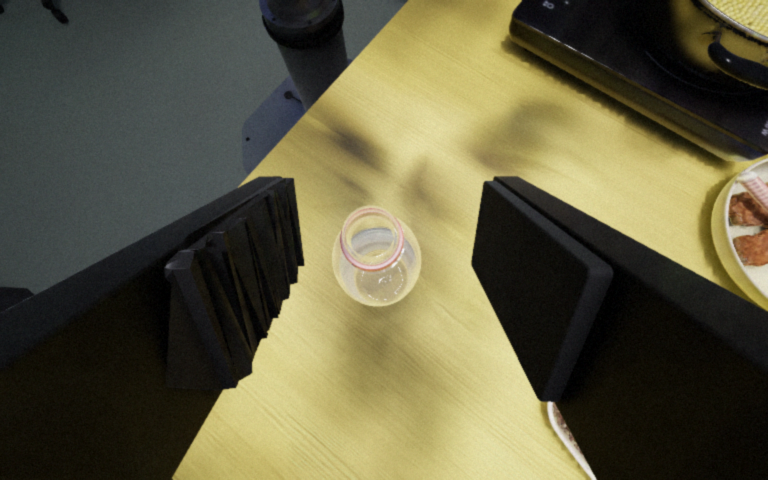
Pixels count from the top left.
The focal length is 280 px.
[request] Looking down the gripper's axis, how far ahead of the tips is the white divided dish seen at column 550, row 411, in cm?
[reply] 10.7
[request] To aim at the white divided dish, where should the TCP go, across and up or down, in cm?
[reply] right: 17.1, down: 25.7
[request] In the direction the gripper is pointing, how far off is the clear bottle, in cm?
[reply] 18.7
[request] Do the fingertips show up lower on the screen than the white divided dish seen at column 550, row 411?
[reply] no
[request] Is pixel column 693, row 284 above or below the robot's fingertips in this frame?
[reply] below
